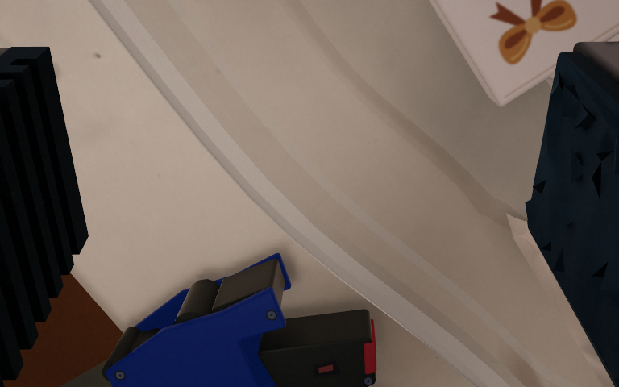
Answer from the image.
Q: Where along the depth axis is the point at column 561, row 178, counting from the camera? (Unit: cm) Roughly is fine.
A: 7 cm
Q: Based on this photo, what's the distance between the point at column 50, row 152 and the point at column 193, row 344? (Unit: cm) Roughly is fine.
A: 22 cm
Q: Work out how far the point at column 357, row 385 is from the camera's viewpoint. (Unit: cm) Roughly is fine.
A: 29 cm
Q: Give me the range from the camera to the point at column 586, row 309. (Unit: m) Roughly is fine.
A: 0.06 m
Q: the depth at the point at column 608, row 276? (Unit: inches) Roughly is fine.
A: 2 in
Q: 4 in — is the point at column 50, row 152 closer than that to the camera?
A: Yes
